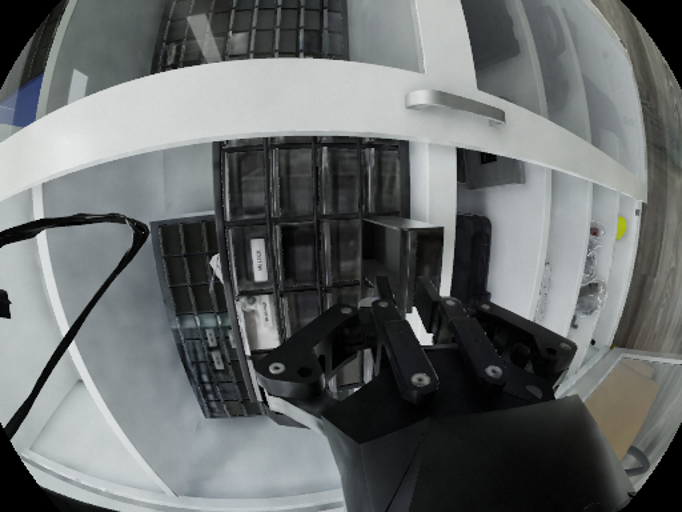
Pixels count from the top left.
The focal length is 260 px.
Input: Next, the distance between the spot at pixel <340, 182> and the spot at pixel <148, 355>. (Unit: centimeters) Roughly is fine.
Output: That's roughly 47 cm.
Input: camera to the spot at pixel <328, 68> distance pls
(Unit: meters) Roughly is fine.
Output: 0.17 m.
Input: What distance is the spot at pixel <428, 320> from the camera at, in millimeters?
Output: The camera is 138 mm from the spot at pixel <428, 320>.
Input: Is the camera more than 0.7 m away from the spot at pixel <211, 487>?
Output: no
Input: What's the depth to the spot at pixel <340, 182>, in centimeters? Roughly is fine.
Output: It's 25 cm away.
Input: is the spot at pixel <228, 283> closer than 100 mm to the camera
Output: no
